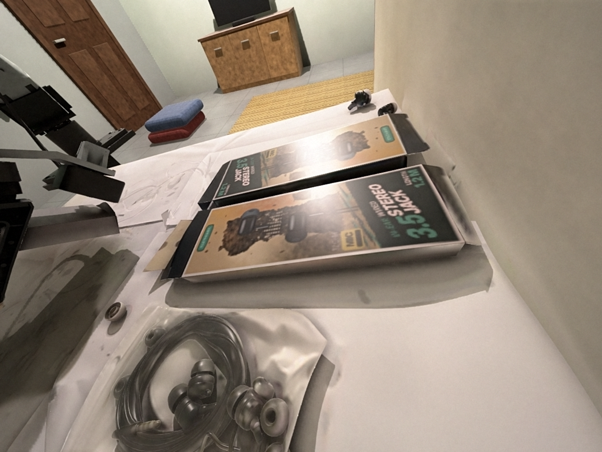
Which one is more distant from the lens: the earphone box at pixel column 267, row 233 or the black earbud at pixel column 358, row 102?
black earbud
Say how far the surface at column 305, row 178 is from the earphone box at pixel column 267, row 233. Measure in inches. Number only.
2.4
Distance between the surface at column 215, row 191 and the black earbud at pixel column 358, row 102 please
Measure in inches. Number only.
8.3
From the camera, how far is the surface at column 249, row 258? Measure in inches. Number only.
5.7
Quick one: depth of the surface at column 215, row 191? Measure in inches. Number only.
8.7
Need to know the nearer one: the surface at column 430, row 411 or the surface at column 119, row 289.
surface at column 430, row 411
